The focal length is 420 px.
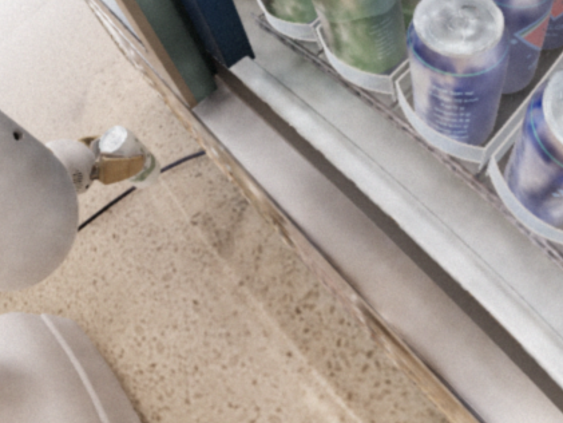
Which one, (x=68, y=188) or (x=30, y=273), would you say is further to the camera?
(x=68, y=188)

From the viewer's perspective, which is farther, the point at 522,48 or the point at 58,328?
the point at 58,328

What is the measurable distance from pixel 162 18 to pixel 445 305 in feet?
1.339

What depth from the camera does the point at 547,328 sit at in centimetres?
28.6

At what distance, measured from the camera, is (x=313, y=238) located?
435mm

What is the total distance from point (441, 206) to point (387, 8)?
0.596 ft

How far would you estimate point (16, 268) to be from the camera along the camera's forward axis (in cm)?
20.2

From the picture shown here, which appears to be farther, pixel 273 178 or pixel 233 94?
pixel 233 94

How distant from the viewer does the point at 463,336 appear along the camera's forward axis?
0.357 m

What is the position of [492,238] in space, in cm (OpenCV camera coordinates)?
(18.4, 2.7, 34.0)

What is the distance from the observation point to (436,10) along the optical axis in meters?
0.221

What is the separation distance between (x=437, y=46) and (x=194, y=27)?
12.99 inches

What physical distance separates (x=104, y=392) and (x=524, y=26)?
0.887m

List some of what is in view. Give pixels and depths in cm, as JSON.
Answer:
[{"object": "white soda can", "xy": [119, 145], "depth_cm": 64.6}]

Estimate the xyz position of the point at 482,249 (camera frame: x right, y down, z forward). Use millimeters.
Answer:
(173, 35, 339)

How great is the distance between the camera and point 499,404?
1.064 ft

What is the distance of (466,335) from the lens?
0.357m

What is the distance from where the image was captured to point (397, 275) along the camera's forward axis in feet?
1.301
